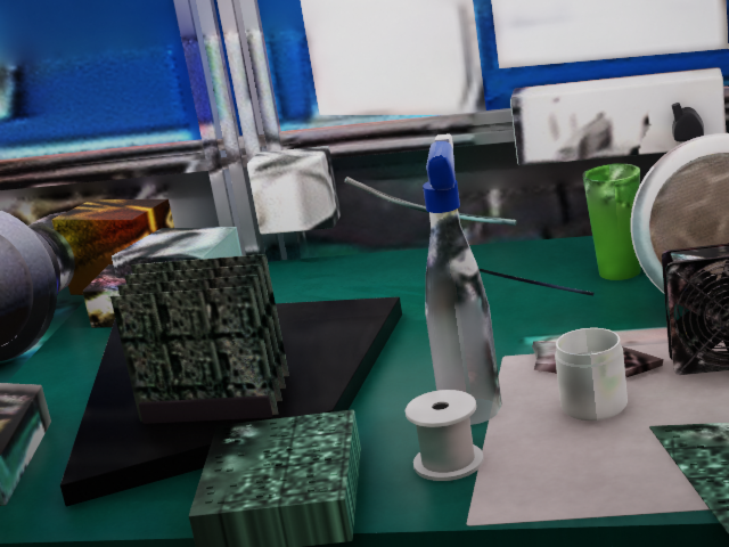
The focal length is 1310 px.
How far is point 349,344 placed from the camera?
1456mm

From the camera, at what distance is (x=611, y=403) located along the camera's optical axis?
125.2cm

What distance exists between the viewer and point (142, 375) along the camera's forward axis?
52.50 inches

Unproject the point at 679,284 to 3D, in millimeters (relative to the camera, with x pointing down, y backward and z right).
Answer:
(11, -1283, 309)

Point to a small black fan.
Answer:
(695, 348)

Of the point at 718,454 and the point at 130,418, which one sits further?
the point at 130,418

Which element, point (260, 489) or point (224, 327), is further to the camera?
point (224, 327)

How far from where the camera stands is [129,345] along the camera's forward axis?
1323 mm

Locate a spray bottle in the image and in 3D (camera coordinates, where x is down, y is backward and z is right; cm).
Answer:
(452, 309), at (3.4, -124.4, 8.4)

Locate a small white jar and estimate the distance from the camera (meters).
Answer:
(581, 382), 1.244 meters

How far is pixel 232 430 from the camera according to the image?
1.264 m

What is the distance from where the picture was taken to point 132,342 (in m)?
1.321

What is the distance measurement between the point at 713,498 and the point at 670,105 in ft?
2.074

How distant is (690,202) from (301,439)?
0.501m

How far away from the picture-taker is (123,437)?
4.353ft

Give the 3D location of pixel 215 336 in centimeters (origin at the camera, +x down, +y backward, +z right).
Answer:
(6.3, -130.1, -14.8)

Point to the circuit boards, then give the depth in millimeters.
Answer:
(205, 356), 1311 millimeters

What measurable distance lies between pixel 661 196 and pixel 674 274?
152 millimetres

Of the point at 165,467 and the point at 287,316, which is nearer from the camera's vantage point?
the point at 165,467

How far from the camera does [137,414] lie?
4.501 ft

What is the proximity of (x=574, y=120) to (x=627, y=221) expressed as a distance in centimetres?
15.8
